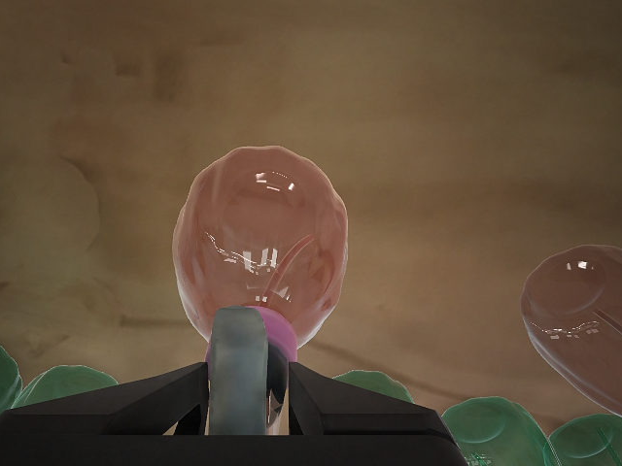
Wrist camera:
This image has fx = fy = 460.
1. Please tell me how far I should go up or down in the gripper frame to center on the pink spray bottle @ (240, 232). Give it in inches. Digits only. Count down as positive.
-1.5
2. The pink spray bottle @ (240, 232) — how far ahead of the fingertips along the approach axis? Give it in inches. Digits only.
1.7
